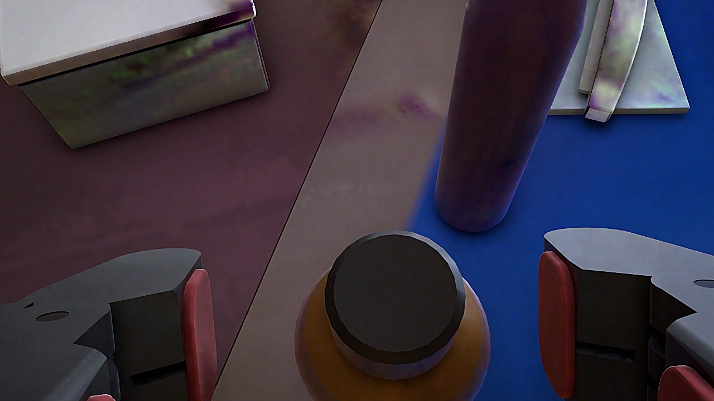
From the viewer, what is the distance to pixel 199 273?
160 mm

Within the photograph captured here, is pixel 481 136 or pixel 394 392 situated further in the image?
pixel 481 136

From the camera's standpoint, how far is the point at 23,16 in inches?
9.81

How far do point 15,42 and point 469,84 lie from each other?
18.2cm

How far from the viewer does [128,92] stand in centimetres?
26.6

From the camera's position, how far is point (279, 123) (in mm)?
289

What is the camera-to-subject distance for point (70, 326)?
113mm

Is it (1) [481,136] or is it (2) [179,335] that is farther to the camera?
(1) [481,136]

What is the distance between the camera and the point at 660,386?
0.318 feet

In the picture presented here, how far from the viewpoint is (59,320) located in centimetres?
11.7

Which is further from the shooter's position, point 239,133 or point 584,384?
point 239,133

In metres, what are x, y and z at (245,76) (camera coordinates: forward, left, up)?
(0.282, 0.052, 0.058)

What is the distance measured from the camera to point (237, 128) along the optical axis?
0.288 m

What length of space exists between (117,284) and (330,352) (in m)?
0.053

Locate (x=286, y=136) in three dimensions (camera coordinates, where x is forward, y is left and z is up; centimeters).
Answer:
(28.5, 3.3, 3.0)

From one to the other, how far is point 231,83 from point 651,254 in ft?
0.652

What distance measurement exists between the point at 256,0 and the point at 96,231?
14.7 cm
